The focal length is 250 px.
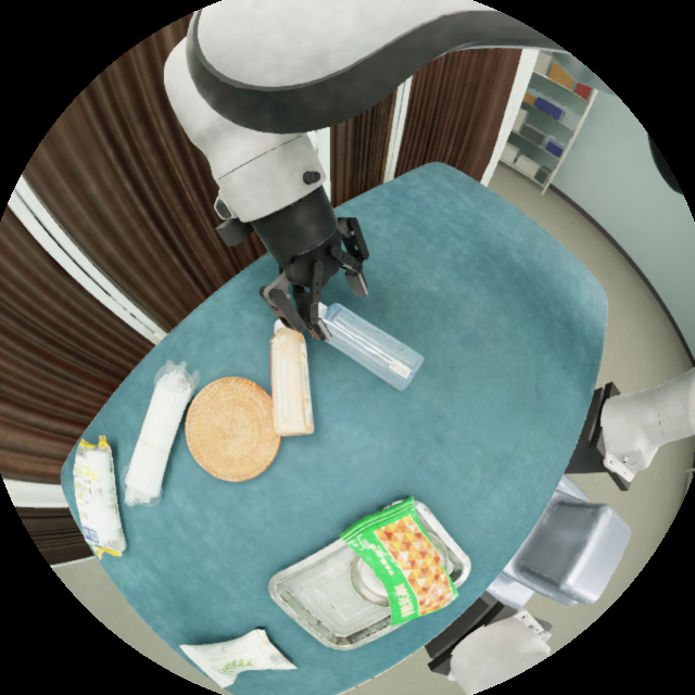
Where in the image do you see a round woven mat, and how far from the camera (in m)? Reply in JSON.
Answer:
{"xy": [219, 415], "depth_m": 0.328}

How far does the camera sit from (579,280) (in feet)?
1.552

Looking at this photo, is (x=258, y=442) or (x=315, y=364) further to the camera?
(x=315, y=364)

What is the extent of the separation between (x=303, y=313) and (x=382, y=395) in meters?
0.166

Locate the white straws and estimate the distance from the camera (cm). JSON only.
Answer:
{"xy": [146, 476], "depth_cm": 25.0}

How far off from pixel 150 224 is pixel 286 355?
1.154ft

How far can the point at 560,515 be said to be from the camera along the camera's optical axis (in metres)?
0.343

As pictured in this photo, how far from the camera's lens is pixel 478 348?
386 millimetres

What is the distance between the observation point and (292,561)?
0.257 meters

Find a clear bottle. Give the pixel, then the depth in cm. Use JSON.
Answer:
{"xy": [363, 341], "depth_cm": 32.9}

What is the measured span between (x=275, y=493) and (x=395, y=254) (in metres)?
0.450

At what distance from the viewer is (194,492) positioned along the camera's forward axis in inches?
11.27

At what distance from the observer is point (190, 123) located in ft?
0.348

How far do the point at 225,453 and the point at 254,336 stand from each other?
0.608ft

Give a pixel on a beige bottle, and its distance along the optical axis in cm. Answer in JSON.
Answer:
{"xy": [295, 406], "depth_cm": 29.8}

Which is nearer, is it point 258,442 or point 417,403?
point 258,442

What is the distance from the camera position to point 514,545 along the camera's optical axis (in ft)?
0.839

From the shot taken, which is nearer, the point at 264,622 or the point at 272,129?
the point at 272,129

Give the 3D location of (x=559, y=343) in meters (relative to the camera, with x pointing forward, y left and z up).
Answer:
(0.395, -0.436, 0.008)

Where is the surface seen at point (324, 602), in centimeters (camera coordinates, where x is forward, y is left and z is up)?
(22.9, 3.3, -35.8)

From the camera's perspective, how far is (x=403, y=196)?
1.772ft
